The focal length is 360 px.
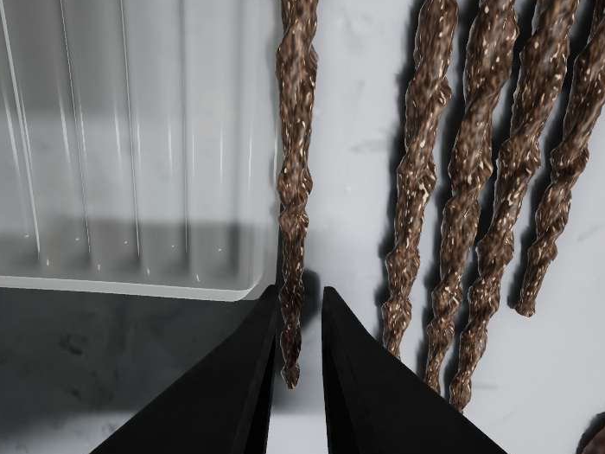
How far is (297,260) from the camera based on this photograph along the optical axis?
0.110m

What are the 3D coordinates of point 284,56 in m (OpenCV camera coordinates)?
(-0.004, -0.044, 0.093)

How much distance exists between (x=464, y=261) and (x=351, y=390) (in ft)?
0.207

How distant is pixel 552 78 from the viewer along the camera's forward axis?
0.094 metres

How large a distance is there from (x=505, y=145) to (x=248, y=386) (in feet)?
0.310

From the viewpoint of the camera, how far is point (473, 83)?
98 mm

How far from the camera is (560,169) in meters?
0.106

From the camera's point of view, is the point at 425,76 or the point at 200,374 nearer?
the point at 200,374

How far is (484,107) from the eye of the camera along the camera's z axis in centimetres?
9.6

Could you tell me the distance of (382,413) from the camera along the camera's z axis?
0.055m

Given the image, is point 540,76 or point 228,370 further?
point 540,76

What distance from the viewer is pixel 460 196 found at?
0.343ft

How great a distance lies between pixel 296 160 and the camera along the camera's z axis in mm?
101

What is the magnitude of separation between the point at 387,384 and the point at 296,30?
0.271 feet

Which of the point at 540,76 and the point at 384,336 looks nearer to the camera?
the point at 540,76

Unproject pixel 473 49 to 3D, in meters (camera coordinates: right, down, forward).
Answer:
(0.046, -0.047, 0.096)

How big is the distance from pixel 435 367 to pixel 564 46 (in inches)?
4.08
